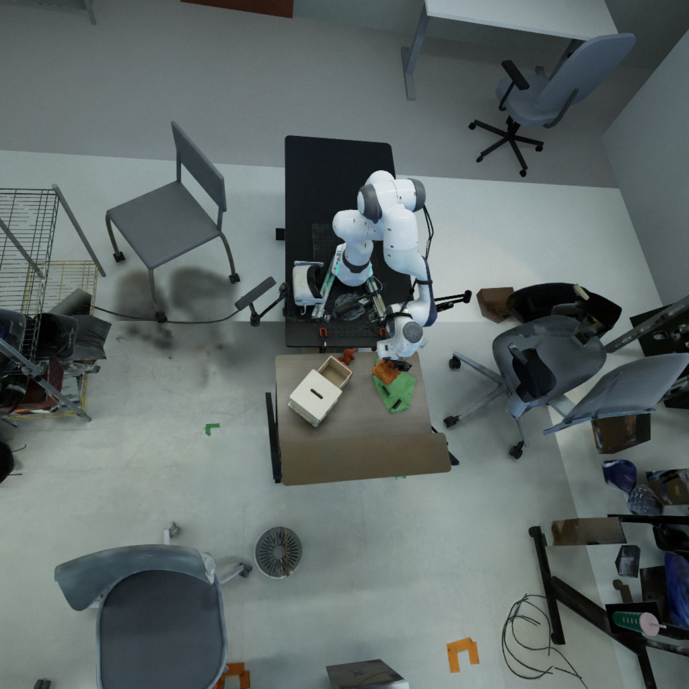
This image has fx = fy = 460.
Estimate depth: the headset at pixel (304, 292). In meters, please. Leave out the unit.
1.9
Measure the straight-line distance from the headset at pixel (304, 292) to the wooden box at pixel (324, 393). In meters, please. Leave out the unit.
0.4
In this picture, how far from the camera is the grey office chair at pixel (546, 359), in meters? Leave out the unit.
2.4
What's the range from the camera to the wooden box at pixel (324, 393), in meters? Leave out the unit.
1.8
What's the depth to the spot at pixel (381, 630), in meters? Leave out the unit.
2.2
